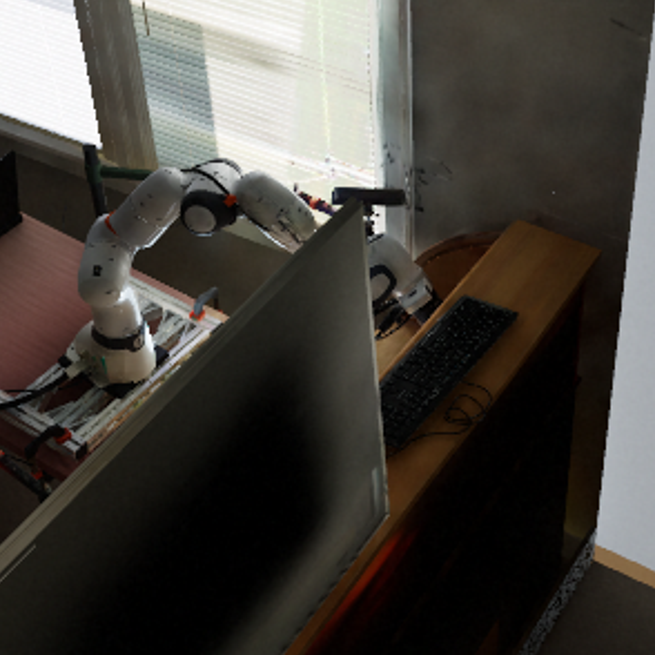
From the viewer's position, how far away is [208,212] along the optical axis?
296.9 centimetres

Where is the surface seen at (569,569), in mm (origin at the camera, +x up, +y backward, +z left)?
(-632, -3714, -634)

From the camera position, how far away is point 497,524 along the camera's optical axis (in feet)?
10.684

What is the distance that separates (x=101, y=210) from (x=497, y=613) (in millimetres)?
1431

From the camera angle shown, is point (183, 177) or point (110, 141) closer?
point (183, 177)

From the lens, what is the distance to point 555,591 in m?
3.667

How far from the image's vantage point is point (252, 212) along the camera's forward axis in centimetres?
300.9

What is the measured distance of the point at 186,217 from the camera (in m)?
2.988

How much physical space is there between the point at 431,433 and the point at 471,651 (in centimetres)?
92.3

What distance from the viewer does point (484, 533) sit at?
319.1cm

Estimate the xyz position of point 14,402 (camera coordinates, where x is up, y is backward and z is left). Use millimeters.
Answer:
(-171, -3375, 731)

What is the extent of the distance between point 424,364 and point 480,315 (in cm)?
18.6

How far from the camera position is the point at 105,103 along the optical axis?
385.8 cm

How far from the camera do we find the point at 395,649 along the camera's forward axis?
115.73 inches

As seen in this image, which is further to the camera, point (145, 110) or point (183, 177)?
point (145, 110)

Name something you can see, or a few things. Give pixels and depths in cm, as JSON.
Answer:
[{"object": "black keyboard", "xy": [417, 388], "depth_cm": 278.2}]

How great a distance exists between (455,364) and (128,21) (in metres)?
1.410

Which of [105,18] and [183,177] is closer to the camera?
[183,177]
